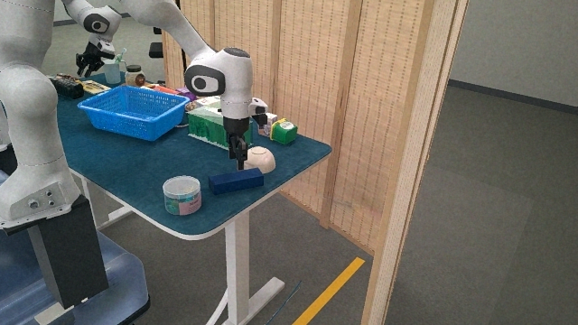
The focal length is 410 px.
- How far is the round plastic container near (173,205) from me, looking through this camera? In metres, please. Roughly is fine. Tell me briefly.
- Maybe 1.11 m.
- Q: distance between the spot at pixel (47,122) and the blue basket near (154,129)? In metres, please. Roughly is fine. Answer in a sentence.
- It's about 0.49 m.
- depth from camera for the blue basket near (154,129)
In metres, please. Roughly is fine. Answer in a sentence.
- I'd say 1.48 m.
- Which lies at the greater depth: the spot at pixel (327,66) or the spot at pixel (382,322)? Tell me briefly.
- Probably the spot at pixel (327,66).
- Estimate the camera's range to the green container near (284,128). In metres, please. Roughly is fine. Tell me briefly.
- Depth: 1.52 m.
